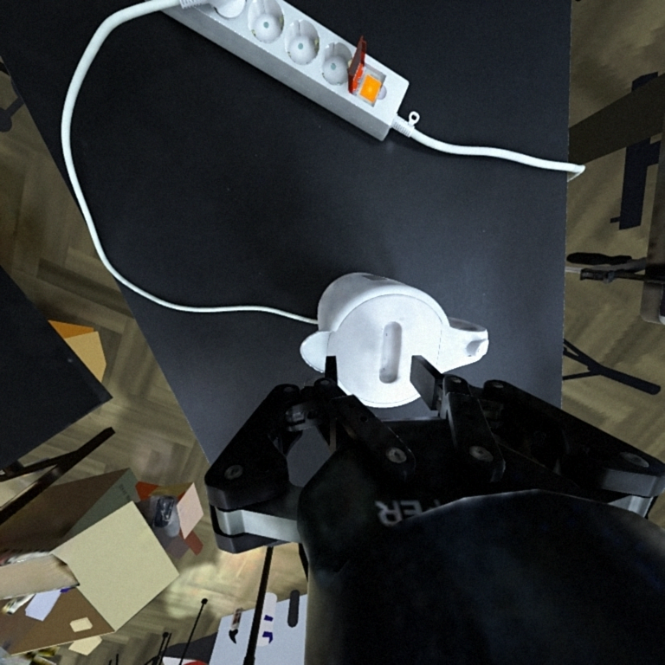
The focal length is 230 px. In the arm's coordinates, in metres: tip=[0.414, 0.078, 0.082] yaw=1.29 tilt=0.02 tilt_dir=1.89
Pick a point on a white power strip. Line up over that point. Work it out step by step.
White power strip: at (300, 51)
Where the gripper would land: (363, 348)
Offset right in the image: about -0.056 m
Offset up in the image: about 0.316 m
Image right, in the arm's axes = (cos(yaw), sin(yaw)) = (cos(1.29), sin(1.29)) = (0.277, 0.961)
Image up, in the arm's axes = (-sin(yaw), cos(yaw)) = (-0.961, 0.277)
Move = offset right * image right + offset up * image up = -0.056 * (0.277, 0.961) + 0.316 * (-0.961, 0.277) = (-0.319, 0.034) m
New position = tip + move = (0.414, 0.078) + (-0.319, 0.034) = (0.095, 0.112) m
Distance to move = sqrt((-0.319)^2 + 0.034^2) = 0.321 m
Lined up already (within 0.02 m)? 0.321 >= 0.02, so no
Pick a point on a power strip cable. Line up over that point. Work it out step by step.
Power strip cable: at (442, 145)
Where the gripper would land: (363, 348)
Offset right in the image: about 0.127 m
Offset up in the image: about 0.226 m
Image right, in the arm's axes = (cos(yaw), sin(yaw)) = (cos(1.29), sin(1.29)) = (0.277, 0.961)
Image up, in the arm's axes = (-sin(yaw), cos(yaw)) = (-0.961, 0.277)
Move = offset right * image right + offset up * image up = 0.127 * (0.277, 0.961) + 0.226 * (-0.961, 0.277) = (-0.182, 0.185) m
New position = tip + move = (0.414, 0.078) + (-0.182, 0.185) = (0.232, 0.263) m
Distance to move = sqrt((-0.182)^2 + 0.185^2) = 0.260 m
Lined up already (within 0.02 m)? 0.260 >= 0.02, so no
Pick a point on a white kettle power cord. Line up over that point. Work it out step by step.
White kettle power cord: at (132, 10)
Where the gripper would land: (363, 348)
Offset right in the image: about -0.216 m
Offset up in the image: about 0.312 m
Image right, in the arm's axes = (cos(yaw), sin(yaw)) = (cos(1.29), sin(1.29)) = (0.277, 0.961)
Image up, in the arm's axes = (-sin(yaw), cos(yaw)) = (-0.961, 0.277)
Move = offset right * image right + offset up * image up = -0.216 * (0.277, 0.961) + 0.312 * (-0.961, 0.277) = (-0.360, -0.121) m
New position = tip + move = (0.414, 0.078) + (-0.360, -0.121) = (0.054, -0.043) m
Distance to move = sqrt((-0.360)^2 + (-0.121)^2) = 0.380 m
Lined up already (within 0.02 m)? 0.380 >= 0.02, so no
